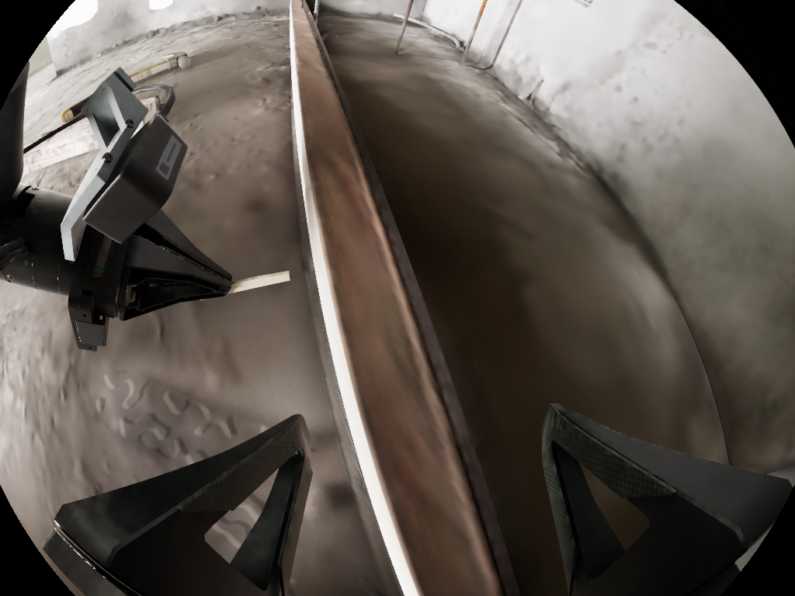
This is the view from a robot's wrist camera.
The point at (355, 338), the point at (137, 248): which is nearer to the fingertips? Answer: The point at (355, 338)
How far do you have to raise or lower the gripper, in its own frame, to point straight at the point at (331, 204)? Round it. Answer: Up by 7 centimeters
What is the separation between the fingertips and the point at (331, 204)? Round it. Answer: 13 centimeters
